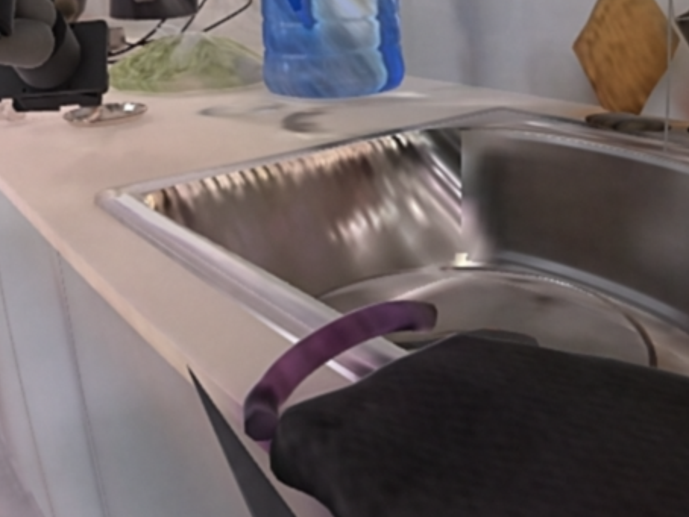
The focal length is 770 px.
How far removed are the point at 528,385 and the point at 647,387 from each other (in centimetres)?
4.3

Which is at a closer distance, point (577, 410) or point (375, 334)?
point (577, 410)

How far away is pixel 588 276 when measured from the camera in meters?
0.70

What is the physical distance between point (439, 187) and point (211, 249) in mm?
350

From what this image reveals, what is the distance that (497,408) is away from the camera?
0.851ft

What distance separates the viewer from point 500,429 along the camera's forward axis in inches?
9.88

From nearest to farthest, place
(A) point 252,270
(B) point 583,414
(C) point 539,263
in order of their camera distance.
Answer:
(B) point 583,414, (A) point 252,270, (C) point 539,263

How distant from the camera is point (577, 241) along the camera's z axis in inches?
27.83

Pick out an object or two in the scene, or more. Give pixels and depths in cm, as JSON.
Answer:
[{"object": "blue water jug", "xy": [351, 20], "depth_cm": 87.1}]

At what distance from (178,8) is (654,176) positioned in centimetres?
84.9

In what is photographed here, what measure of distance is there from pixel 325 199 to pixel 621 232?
0.878 ft

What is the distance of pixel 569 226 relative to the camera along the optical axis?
27.95 inches

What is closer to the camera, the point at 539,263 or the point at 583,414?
the point at 583,414

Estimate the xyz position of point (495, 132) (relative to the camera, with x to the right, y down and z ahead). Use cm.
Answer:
(14.8, -12.0, 73.5)

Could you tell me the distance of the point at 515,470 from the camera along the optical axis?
23.2 centimetres

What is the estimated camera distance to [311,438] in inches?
10.36

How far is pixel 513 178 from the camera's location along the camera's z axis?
2.423 feet

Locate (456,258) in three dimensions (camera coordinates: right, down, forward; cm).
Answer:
(11.3, 0.1, 78.0)
